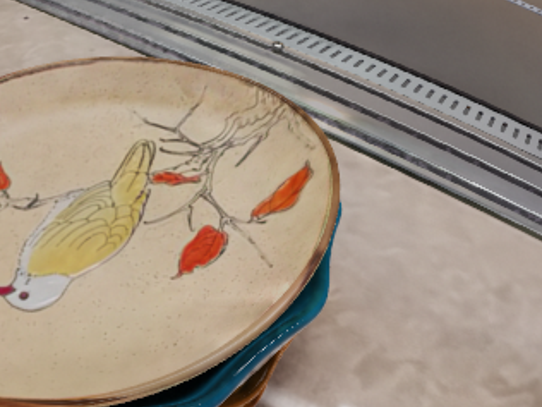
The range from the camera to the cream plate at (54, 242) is 7.4 in.
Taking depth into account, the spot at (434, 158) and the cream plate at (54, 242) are 10.1 in apart.
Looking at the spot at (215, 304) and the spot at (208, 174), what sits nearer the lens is the spot at (215, 304).
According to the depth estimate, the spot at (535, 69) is 19.1 in from the camera.
